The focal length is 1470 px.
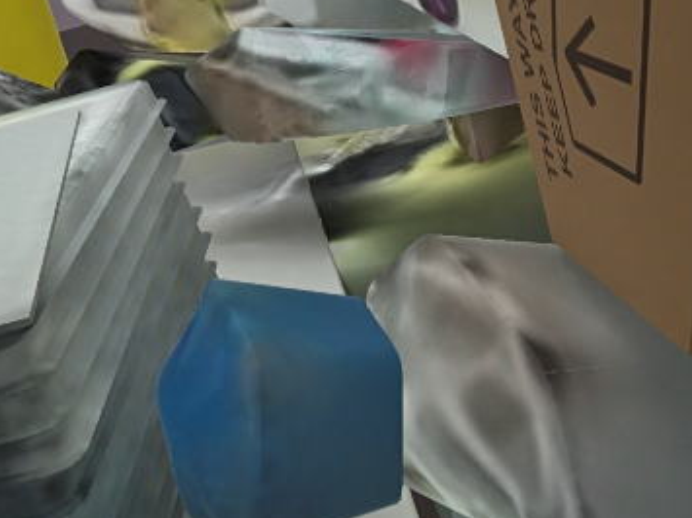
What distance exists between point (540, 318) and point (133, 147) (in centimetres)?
15.7

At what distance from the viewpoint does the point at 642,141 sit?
0.228 m

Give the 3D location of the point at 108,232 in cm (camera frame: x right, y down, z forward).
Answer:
(-5.8, -0.6, 35.9)

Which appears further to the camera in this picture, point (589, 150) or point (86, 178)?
point (86, 178)

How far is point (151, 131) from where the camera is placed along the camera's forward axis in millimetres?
441

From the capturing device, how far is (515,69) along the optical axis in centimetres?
30.0

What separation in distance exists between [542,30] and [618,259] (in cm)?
4.4

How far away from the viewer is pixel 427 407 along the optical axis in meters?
0.296

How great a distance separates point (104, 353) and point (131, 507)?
0.114ft

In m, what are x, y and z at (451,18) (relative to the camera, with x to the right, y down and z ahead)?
(0.038, -0.087, 0.528)

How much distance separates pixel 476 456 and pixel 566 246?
0.050 metres

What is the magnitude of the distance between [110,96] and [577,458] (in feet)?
0.733

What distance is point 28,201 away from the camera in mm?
333

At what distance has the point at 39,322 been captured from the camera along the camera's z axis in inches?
11.45

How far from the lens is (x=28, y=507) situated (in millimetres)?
288

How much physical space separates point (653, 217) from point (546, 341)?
0.055m

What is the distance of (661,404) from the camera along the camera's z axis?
0.289 meters

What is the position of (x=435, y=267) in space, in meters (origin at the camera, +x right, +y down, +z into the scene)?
(0.018, 0.002, 0.301)

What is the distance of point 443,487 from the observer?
0.982ft

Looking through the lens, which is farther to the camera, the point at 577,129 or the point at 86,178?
the point at 86,178
